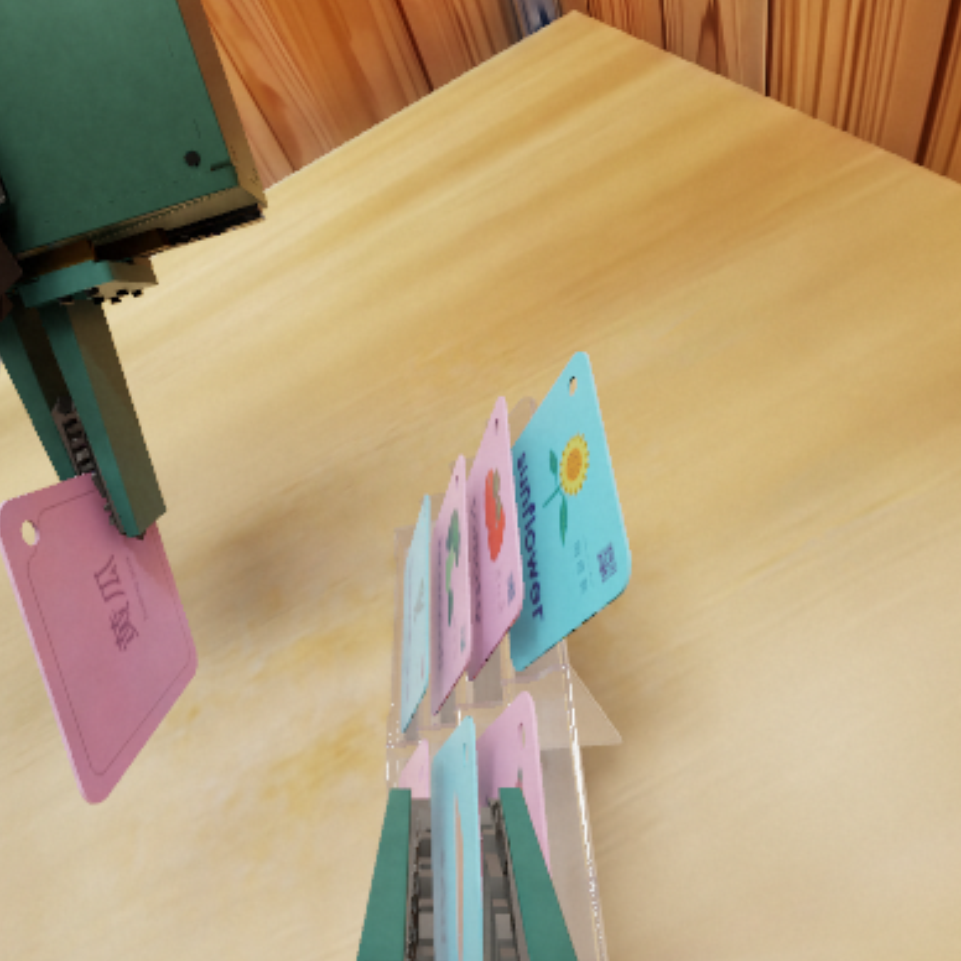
Where does the surface at (957, 3) sit, left or right, with respect to the gripper? Use a full sentence.
Answer:
With the gripper as reference, the surface at (957, 3) sits to the right.
Should the end effector go left or right so it's aligned with the surface at (608, 622)? Use a full sentence.
Answer:
From the hand's current position, the surface at (608, 622) is to the right.
Give the along-axis distance from the fingertip plane to the surface at (447, 878). Use a full sentence.
Answer:
Projected onto the approach axis, the distance from the fingertips to the surface at (447, 878) comes to 0.084 metres.
How far forward, along the gripper's axis, is the pink broccoli flash card @ (449, 575) from the tips of the jaws? Use a full sentence.
Answer:
The forward offset of the pink broccoli flash card @ (449, 575) from the gripper's fingertips along the gripper's axis is 0.132 metres.
